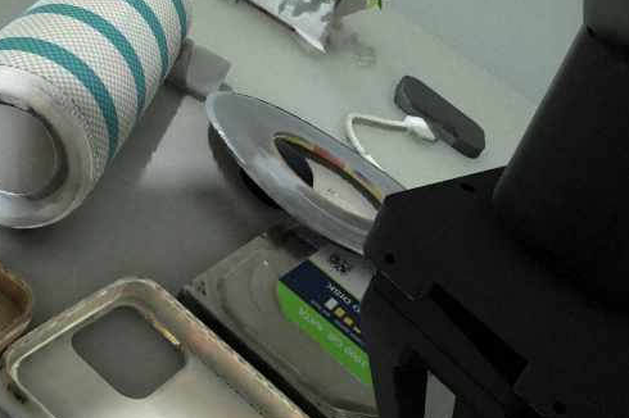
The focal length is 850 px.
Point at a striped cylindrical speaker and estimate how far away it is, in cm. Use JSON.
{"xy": [3, 140], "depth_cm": 33.1}
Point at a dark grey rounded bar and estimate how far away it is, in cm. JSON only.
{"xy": [455, 121], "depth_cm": 66.0}
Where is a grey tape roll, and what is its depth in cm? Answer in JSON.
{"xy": [240, 112], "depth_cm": 47.8}
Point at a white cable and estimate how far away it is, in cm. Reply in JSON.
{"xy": [411, 123], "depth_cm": 62.4}
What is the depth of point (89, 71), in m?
0.34
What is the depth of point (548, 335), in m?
0.16
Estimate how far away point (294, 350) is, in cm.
34.6
